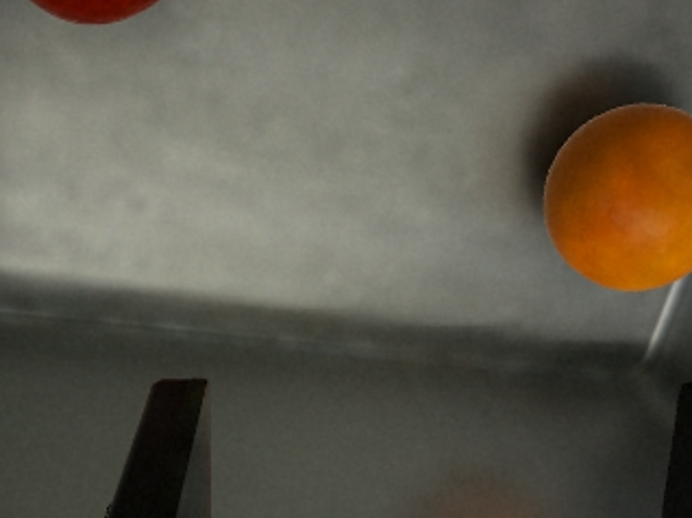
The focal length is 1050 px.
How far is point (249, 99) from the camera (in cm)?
22.3
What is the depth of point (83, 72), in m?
0.211
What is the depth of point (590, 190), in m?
0.224
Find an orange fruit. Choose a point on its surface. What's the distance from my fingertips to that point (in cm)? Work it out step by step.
Where the fingertips would meet: at (434, 452), depth ≈ 12.2 cm
Orange fruit: at (653, 212), depth ≈ 22.0 cm
Forward = object depth - fingertip depth = 22.0 - 12.2 = 9.8 cm
Right of the fingertips ≈ 5.4 cm
Down from the fingertips ≈ -3.5 cm
Total distance = sqrt(forward^2 + right^2 + down^2) = sqrt(9.8^2 + 5.4^2 + (-3.5)^2) = 11.7 cm
